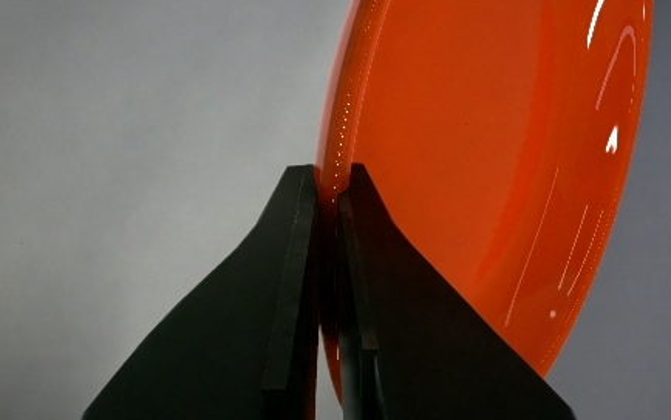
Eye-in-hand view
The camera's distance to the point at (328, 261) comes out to 6.7 in.
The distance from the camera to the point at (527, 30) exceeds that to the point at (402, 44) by 1.9 in.
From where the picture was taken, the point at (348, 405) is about 6.1 in away.
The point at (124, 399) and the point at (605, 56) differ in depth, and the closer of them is the point at (124, 399).
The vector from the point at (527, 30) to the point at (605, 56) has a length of 1.5 in.
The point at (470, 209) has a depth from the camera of 9.8 in.
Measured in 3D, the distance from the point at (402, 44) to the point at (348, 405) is 3.1 in.
